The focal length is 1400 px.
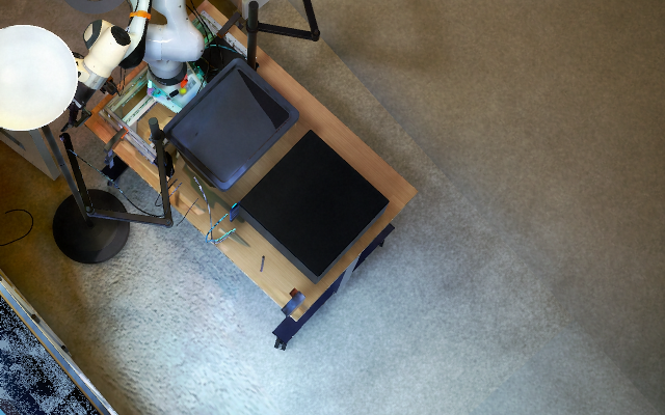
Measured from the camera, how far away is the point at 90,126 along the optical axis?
4665 mm

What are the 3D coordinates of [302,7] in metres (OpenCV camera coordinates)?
(-0.118, -0.798, 5.602)

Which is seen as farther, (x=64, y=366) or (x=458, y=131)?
(x=458, y=131)

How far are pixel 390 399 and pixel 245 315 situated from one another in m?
0.63

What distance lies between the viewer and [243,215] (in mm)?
4568

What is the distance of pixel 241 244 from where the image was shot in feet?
15.12

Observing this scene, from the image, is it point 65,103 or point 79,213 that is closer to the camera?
point 65,103

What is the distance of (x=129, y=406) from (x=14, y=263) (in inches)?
27.49

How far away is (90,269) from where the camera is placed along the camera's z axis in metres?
5.31

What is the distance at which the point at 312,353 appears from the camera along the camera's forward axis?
5.30 metres

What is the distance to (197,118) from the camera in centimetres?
446.8

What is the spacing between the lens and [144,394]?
522.1cm

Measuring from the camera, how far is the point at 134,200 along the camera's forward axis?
5.38 metres

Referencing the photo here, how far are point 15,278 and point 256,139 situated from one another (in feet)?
4.42

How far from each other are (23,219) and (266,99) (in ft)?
4.39

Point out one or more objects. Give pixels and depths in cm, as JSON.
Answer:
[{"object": "floor lamp", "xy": [29, 95], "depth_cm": 366.3}, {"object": "flat black box", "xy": [294, 206], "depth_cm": 448.5}]

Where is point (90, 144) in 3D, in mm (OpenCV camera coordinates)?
(-932, -243, 5417)

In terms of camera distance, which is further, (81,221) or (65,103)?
(81,221)
